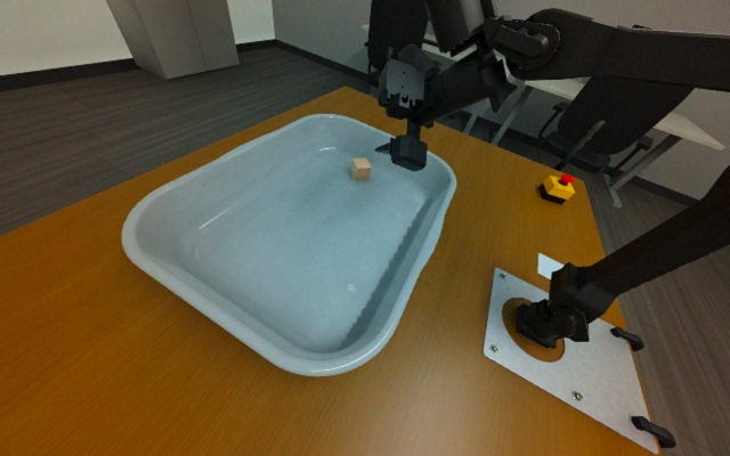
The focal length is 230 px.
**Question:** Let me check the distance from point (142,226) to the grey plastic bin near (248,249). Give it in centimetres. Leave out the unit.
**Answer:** 16.4

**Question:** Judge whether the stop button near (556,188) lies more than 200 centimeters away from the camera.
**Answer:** no

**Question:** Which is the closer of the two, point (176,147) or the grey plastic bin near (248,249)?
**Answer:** grey plastic bin near (248,249)

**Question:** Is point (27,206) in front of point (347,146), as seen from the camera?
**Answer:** no

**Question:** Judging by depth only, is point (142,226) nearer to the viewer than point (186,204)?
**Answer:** yes

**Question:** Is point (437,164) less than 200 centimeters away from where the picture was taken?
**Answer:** yes

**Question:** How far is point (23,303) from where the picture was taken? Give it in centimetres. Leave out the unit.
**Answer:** 35.3

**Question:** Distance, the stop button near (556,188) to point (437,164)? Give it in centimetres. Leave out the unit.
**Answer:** 44.2

